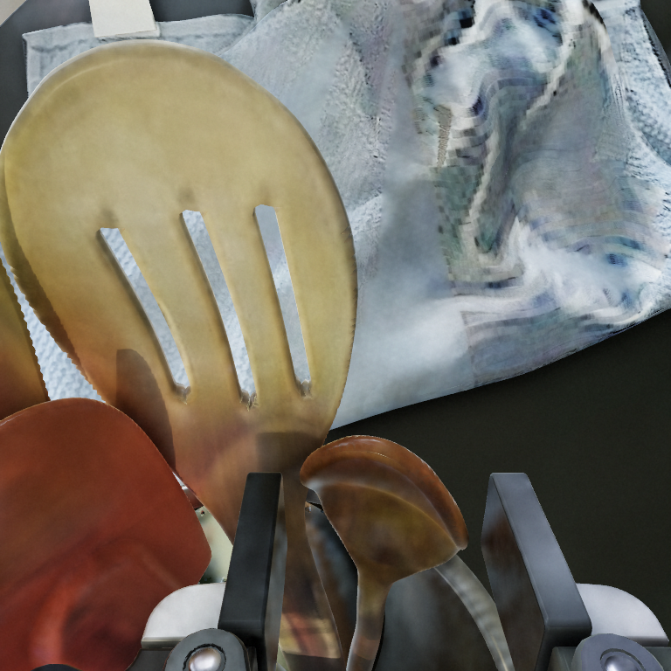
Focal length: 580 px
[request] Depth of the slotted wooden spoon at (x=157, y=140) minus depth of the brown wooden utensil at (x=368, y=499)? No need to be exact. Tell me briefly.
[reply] Around -2 inches, I think.
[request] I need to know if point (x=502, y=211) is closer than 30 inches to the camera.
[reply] Yes.
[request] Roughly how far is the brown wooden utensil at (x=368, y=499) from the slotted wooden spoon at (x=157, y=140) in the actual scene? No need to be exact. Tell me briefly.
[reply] Roughly 4 inches in a straight line.
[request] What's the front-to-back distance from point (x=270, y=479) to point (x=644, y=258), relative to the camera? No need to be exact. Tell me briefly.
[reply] 9 inches more distance.
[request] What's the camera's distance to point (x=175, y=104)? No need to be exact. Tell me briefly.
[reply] That's 3 inches.
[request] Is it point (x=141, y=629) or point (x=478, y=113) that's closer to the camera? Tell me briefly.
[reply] Point (x=141, y=629), it seems.
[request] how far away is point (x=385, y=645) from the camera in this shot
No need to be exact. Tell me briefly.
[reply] Roughly 11 inches.
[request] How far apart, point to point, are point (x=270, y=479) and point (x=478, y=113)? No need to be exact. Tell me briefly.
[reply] roughly 11 inches
